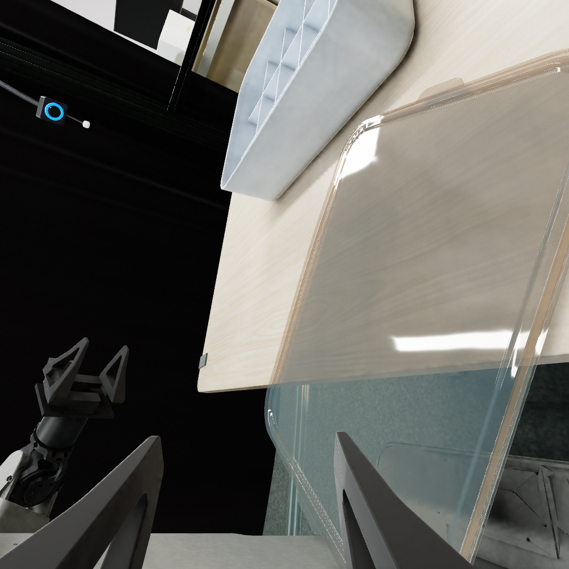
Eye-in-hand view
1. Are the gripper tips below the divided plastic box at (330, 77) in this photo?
Yes.
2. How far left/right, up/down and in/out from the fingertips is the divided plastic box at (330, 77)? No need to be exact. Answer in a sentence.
The move is 6 cm to the right, 13 cm up and 28 cm forward.
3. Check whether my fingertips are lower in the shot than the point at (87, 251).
Yes.
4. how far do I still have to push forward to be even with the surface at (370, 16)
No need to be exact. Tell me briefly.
About 25 cm along the axis.
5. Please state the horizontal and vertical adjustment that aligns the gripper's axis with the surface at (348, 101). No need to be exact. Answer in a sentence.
Move 8 cm to the right and 12 cm up.
